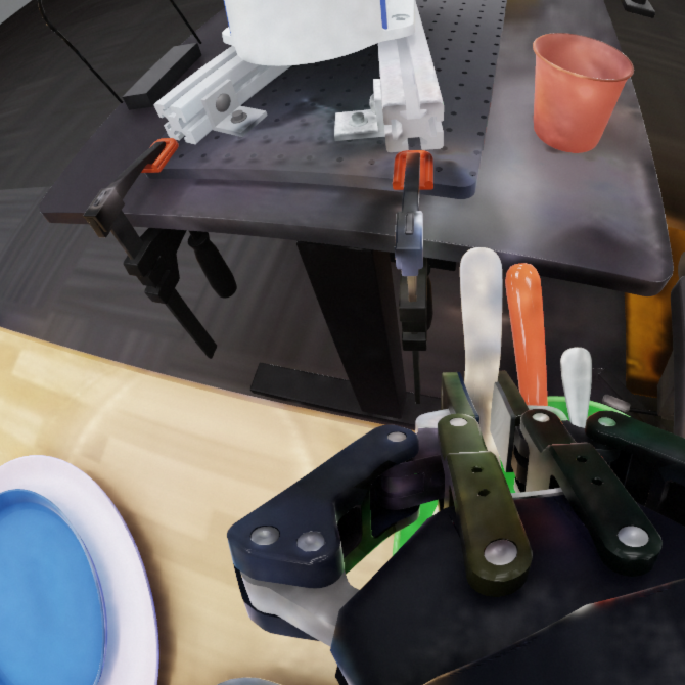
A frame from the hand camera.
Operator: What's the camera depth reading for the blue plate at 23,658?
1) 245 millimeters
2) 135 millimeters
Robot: 1
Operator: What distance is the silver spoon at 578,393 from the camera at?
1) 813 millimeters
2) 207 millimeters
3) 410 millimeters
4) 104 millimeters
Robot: 2
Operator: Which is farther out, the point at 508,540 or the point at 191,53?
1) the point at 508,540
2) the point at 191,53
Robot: 2
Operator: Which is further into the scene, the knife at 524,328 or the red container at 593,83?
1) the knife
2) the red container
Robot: 2
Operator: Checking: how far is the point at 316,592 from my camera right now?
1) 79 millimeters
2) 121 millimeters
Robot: 1
